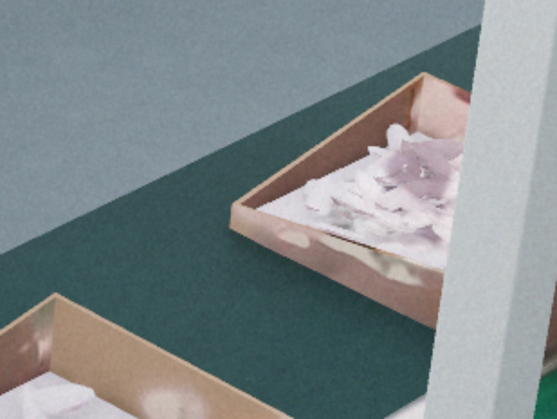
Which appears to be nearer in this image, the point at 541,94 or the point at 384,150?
the point at 541,94

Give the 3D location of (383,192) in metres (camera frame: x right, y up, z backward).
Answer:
(0.082, 0.014, -2.805)

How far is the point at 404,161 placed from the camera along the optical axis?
2.81m

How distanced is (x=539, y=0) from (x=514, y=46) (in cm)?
2.7

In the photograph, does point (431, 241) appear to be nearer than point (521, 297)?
No

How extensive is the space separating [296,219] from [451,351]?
1.13 metres

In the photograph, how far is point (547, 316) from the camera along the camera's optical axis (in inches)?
64.55

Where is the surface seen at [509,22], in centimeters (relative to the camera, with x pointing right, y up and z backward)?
(10.1, 8.2, -155.5)

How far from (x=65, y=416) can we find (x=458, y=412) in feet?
2.85

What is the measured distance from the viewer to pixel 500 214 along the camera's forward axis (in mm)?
1593

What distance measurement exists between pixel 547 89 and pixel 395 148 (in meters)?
1.31

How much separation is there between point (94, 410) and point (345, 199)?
14.09 inches

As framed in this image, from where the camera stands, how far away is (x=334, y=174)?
283.8cm

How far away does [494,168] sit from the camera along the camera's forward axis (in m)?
1.59

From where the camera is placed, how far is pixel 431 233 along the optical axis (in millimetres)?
2768

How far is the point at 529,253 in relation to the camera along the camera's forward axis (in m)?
1.60

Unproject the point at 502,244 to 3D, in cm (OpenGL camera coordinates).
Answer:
(10.0, -1.6, -159.8)

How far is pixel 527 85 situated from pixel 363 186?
4.018 ft

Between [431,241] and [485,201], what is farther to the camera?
[431,241]

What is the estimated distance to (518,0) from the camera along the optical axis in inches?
60.95

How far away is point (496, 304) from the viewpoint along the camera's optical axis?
1.61 meters
